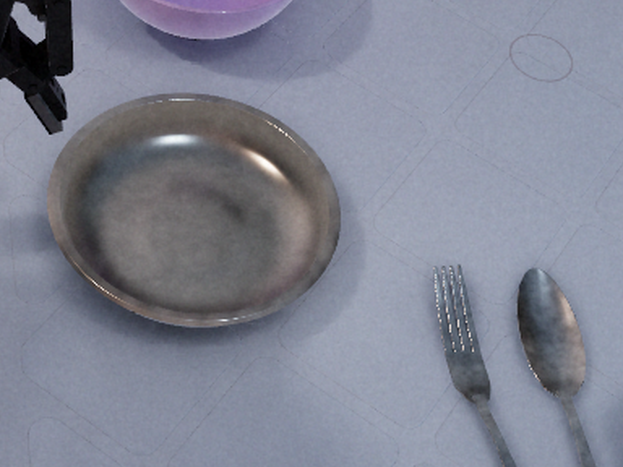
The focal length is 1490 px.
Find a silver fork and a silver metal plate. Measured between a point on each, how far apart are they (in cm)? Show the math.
Silver fork: pixel (472, 367), depth ≈ 83.6 cm
Silver metal plate: pixel (130, 187), depth ≈ 88.7 cm
Gap in the image plane ≈ 22.0 cm
Depth gap = 88.7 - 83.6 = 5.1 cm
Straight-line distance = sqrt(gap in the image plane^2 + depth gap^2) = sqrt(22.0^2 + 5.1^2) = 22.6 cm
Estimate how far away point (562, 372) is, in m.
0.842
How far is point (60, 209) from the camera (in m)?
0.831
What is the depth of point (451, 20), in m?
1.031
